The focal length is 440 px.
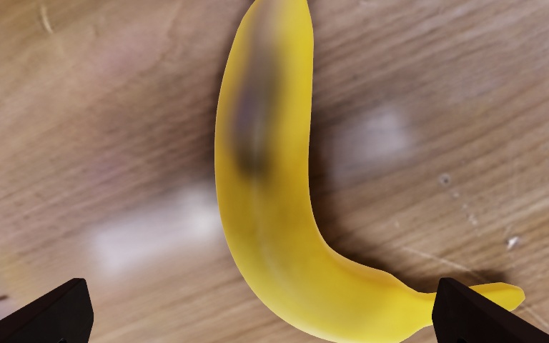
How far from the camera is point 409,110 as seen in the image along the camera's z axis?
0.190m

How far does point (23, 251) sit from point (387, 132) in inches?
6.80

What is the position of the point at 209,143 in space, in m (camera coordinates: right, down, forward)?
(-0.028, -0.012, 0.192)

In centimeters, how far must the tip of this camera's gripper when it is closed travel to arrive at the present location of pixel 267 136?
6.1

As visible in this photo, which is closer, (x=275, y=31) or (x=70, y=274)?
(x=275, y=31)

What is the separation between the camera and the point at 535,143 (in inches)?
7.62

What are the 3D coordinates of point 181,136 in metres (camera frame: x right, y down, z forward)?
(-0.040, -0.015, 0.192)

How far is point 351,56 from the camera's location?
0.185 m

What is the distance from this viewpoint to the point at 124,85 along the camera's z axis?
0.613 ft

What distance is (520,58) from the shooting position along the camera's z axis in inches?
7.31

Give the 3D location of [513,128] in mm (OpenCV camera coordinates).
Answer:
(104, -19, 192)

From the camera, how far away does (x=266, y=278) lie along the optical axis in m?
0.167

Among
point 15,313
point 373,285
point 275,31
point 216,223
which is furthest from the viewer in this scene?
point 216,223

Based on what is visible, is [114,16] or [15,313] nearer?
[15,313]

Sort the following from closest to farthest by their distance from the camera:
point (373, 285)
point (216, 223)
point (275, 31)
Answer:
point (275, 31) < point (373, 285) < point (216, 223)

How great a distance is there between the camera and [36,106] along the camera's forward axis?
7.41 inches

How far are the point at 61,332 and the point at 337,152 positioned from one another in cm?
12.9

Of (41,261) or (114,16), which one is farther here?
(41,261)

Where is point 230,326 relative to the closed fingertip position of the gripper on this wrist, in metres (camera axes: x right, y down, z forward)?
(-0.018, 0.042, 0.097)

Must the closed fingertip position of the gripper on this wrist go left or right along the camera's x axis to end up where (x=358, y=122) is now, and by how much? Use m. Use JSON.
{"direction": "right", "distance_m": 0.039}

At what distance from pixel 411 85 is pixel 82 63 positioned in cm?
13.9

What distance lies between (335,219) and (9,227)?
0.484ft

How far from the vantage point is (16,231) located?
0.200 m

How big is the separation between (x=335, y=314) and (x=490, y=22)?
5.30 inches

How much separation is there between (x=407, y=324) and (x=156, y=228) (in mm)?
115

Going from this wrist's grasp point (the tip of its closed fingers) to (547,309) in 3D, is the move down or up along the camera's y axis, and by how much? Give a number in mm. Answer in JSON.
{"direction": "down", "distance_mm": 34}

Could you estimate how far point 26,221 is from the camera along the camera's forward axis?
7.85 inches
